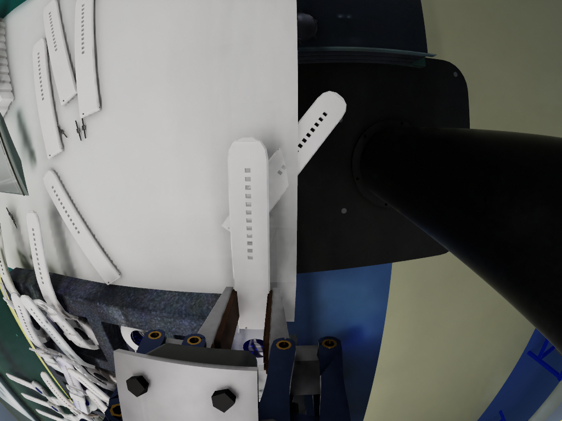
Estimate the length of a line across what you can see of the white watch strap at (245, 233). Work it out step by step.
True span ≈ 2.1 cm
Opposite edges: (230, 234), (269, 232)
Span in pixels = √((269 - 230)² + (234 - 232)²) = 39 px
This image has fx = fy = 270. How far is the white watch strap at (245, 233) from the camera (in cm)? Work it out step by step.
Distance = focal length · true span / span in pixels = 270 · 2.1 / 39 = 14.5 cm
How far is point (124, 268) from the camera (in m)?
0.20
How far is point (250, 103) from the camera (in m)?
0.16
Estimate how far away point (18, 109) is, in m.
0.16
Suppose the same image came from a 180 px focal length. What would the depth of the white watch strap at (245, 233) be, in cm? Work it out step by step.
Distance = focal length · true span / span in pixels = 180 · 2.1 / 39 = 9.7 cm
